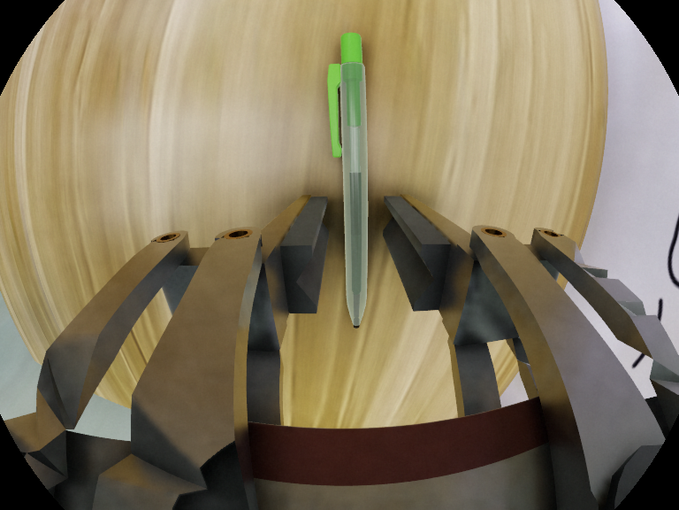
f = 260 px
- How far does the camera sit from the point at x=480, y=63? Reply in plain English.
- Maybe 4 inches.
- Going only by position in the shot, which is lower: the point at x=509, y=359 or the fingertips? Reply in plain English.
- The point at x=509, y=359 is lower in the shot.
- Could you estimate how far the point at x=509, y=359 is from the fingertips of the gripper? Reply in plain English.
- approx 8 inches
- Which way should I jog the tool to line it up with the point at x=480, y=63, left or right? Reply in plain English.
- The point at x=480, y=63? right.
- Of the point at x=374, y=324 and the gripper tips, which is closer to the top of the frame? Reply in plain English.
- The gripper tips are nearer the top of the frame than the point at x=374, y=324.
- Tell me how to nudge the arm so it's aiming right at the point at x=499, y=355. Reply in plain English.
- You'd go 5 inches to the right and 5 inches down.
